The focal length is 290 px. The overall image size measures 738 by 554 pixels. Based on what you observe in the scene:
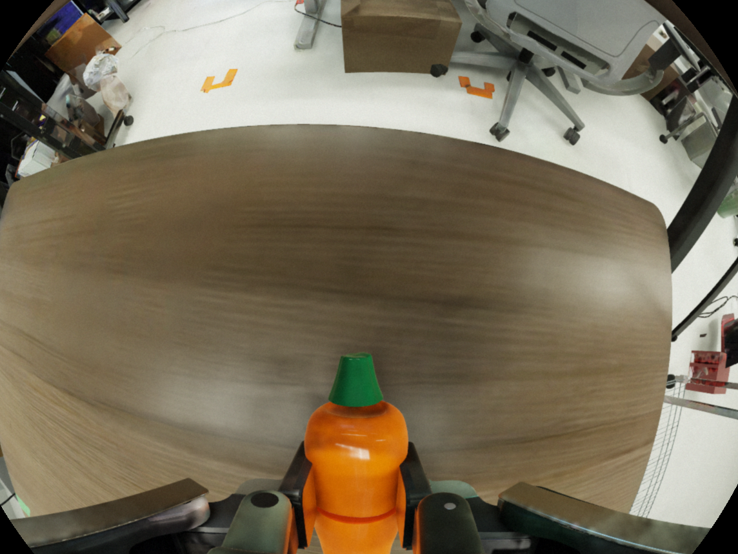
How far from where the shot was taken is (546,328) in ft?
0.398

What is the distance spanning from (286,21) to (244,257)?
60.51 inches

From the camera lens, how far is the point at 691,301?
84.7 centimetres

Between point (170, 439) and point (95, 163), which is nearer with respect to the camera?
point (170, 439)

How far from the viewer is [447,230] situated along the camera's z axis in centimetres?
12.6

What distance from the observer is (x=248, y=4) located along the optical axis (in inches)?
40.21

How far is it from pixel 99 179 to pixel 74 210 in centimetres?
3.1

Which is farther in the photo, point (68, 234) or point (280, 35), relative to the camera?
point (280, 35)

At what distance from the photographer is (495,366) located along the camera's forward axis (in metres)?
0.119

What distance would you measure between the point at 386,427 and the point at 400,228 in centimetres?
8.3

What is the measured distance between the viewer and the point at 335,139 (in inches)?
5.18

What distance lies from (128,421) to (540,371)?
22.0cm

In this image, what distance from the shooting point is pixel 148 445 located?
107 mm

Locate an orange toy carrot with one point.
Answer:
[355,456]

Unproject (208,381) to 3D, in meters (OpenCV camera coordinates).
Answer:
(-0.074, 0.048, 0.114)

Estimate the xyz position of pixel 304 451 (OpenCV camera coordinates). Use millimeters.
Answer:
(-21, 56, 80)

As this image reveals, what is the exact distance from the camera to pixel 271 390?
0.115 metres

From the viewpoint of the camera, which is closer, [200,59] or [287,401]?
[287,401]
